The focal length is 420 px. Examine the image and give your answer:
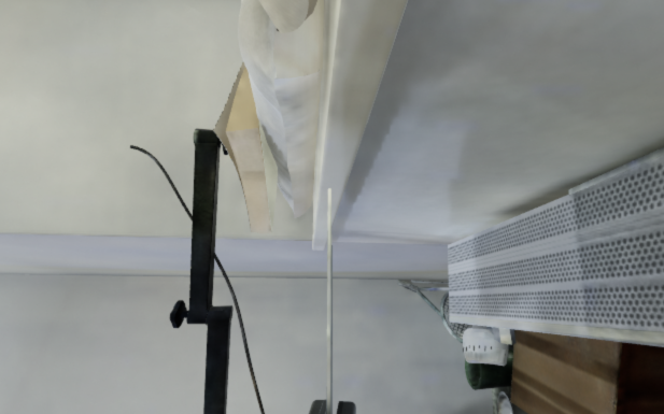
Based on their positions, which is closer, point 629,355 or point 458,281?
point 458,281

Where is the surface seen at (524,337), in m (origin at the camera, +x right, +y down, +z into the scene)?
(0.520, 0.352, 1.105)

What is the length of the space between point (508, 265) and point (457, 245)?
15.3 centimetres

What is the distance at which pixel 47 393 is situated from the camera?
1557mm

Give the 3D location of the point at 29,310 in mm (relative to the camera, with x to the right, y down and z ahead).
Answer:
(-1129, 389, 1619)

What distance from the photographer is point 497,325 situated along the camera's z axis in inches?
17.83

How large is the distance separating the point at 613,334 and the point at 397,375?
148.0 cm

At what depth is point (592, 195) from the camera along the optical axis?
0.310 metres

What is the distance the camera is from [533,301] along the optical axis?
15.14 inches

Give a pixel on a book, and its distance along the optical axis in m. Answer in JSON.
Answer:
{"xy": [257, 190], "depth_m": 0.453}

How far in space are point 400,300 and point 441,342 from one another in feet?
0.772

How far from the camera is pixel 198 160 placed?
0.533 m

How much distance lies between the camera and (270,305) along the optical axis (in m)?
1.672

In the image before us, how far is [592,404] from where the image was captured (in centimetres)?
82.6

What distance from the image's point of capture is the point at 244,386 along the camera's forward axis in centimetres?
159.8

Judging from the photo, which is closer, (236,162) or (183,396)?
(236,162)

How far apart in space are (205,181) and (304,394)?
1309mm

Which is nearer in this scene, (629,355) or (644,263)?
(644,263)
